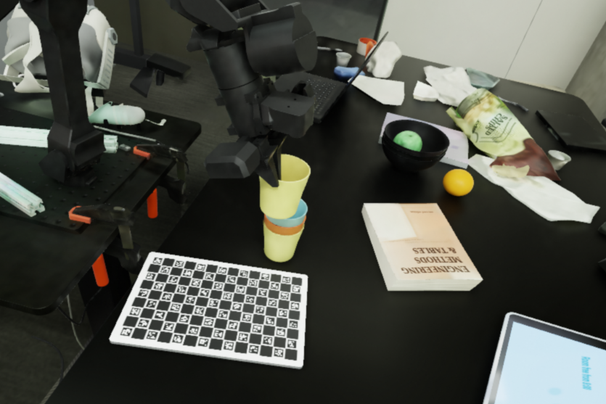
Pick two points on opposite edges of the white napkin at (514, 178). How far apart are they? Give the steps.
True span: about 36.6 cm
Opposite edges: (474, 155), (589, 223)
Span in pixels = sqrt((589 - 474)^2 + (223 - 155)^2) = 134 px
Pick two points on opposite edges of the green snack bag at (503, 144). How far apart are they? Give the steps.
True span: about 12.9 cm
Opposite edges: (489, 156), (524, 128)
Span in pixels = sqrt((524 - 489)^2 + (156 - 128)^2) = 45 px
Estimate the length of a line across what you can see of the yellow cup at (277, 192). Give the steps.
True span: about 10.4 cm
Opposite edges: (269, 216), (292, 155)
Span in pixels = sqrt((292 - 269)^2 + (216 - 155)^2) = 65 px
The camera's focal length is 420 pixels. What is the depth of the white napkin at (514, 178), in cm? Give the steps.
Distance = focal length * true span / span in pixels = 420 * 36.6 / 134 = 114.7 cm
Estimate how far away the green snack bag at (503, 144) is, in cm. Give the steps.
Distance = focal length * true span / span in pixels = 420 * 12.9 / 45 = 120.4 cm
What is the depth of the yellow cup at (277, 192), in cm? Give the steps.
Distance = focal length * true span / span in pixels = 420 * 10.4 / 65 = 67.2 cm
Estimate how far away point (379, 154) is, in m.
1.22
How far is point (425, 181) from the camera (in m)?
1.15
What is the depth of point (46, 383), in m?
1.33
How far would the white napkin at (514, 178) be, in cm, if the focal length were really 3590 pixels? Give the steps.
Distance = focal length * true span / span in pixels = 3590 * 36.6 / 134 = 980.6 cm
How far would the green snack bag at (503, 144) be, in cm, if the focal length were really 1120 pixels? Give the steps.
Distance = focal length * true span / span in pixels = 1120 * 12.9 / 45 = 321.1 cm
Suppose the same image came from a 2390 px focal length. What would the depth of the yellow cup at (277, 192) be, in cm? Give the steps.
Distance = focal length * true span / span in pixels = 2390 * 10.4 / 65 = 382.4 cm
